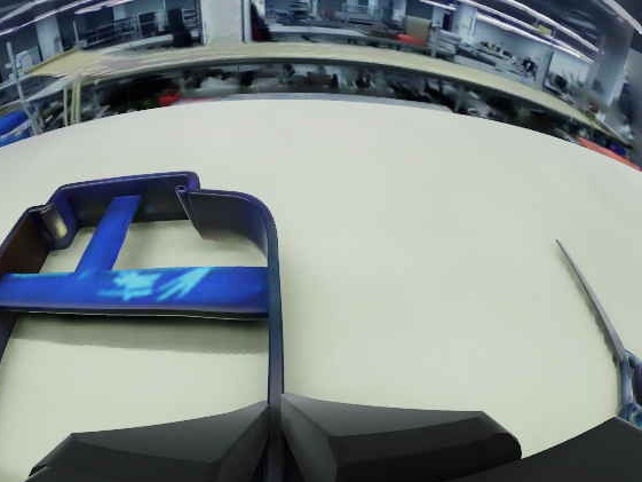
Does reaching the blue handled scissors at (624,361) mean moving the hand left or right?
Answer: right
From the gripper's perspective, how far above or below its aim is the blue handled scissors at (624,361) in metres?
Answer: down: 0.008 metres
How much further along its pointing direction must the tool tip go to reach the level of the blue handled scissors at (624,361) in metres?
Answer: about 0.008 metres
